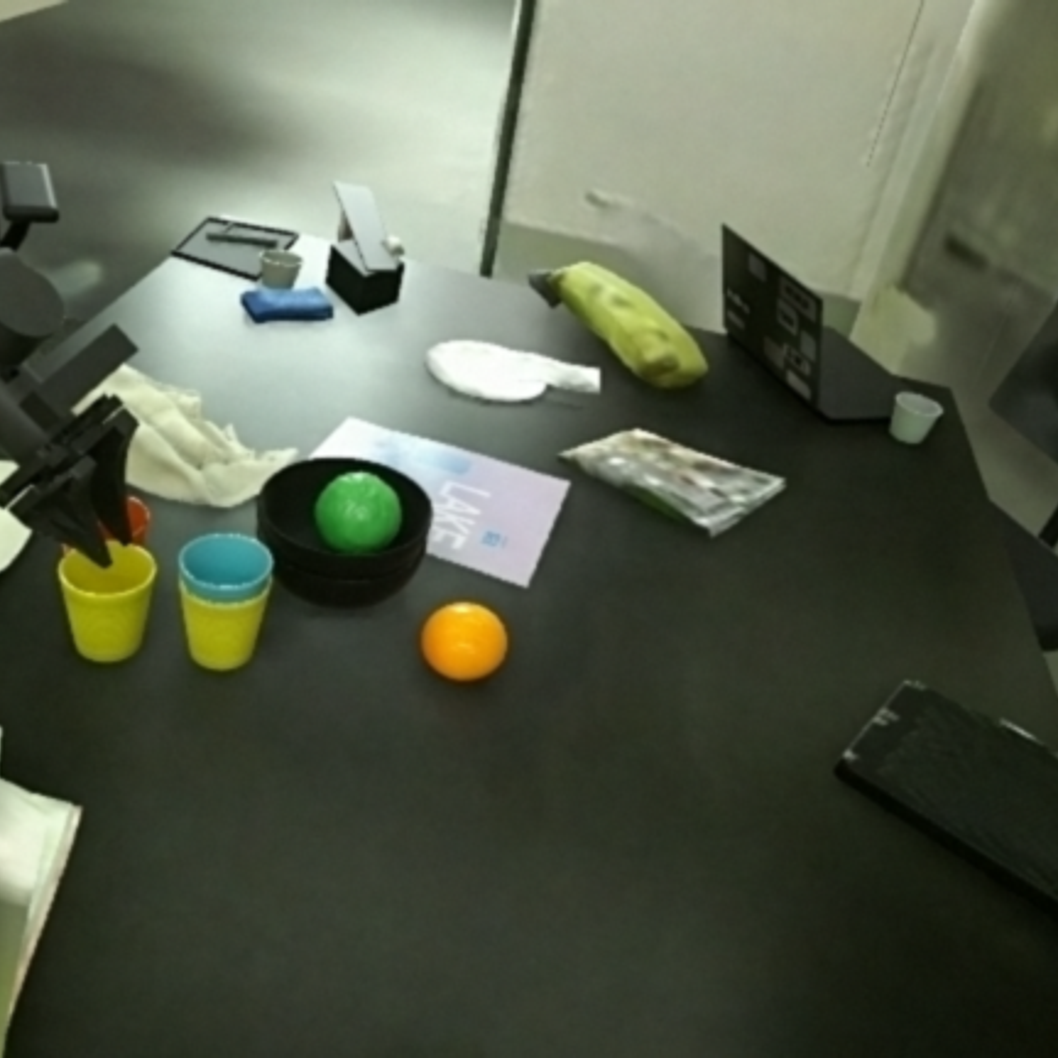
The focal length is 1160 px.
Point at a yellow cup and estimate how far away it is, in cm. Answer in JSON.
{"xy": [231, 642], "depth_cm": 100.2}
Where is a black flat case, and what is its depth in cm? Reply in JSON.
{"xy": [1012, 784], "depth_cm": 105.2}
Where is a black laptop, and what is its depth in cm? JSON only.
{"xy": [814, 366], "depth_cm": 165.2}
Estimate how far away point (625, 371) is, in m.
1.69
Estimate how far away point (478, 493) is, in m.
1.33
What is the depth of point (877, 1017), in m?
0.85
